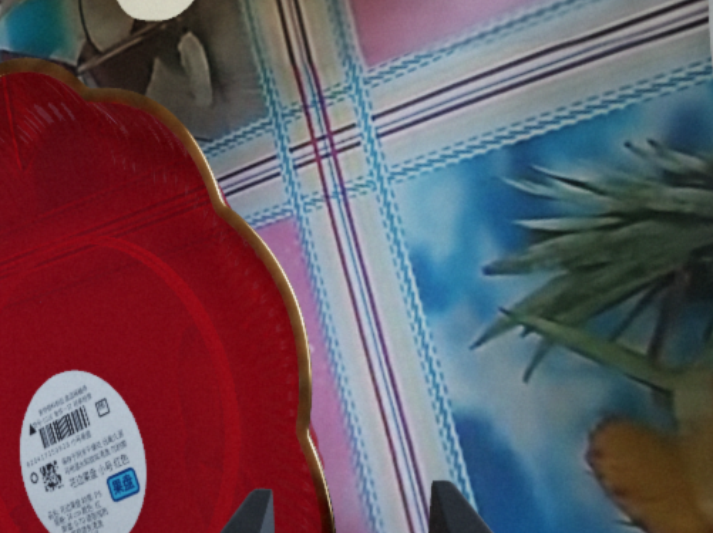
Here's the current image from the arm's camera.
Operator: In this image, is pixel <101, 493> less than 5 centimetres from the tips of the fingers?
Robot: no
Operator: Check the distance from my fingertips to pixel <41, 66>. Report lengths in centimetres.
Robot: ~10.8 centimetres
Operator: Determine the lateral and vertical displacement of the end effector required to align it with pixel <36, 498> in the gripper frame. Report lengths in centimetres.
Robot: 8.1 centimetres left, 5.0 centimetres down
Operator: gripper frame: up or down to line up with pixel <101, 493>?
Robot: down
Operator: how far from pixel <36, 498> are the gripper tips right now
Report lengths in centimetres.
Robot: ~10.9 centimetres
